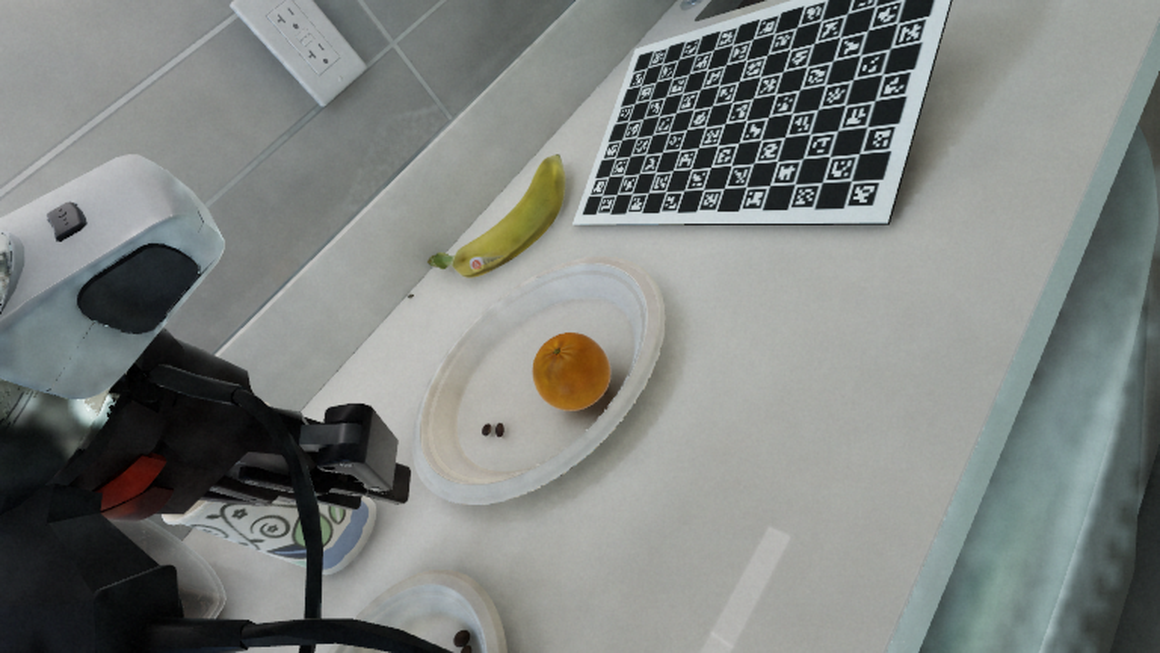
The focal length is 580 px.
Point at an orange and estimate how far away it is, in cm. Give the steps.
Location: (574, 362)
Edges: (543, 399), (597, 344)
Span in the image = √((597 − 543)² + (399 − 344)²) = 77 px
Real span ≈ 5.0 cm
Depth = focal length × real span / span in the image = 580 × 5.0 / 77 = 37.7 cm
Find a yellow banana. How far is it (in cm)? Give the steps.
Location: (512, 242)
Edges: (456, 272), (564, 179)
Span in the image = √((564 − 456)² + (272 − 179)²) = 143 px
Real span ≈ 15.4 cm
Depth = focal length × real span / span in the image = 580 × 15.4 / 143 = 62.5 cm
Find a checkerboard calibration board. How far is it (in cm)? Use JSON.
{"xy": [817, 85], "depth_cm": 43.1}
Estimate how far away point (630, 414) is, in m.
0.374
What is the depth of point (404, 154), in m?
0.682
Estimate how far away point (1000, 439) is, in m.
0.277
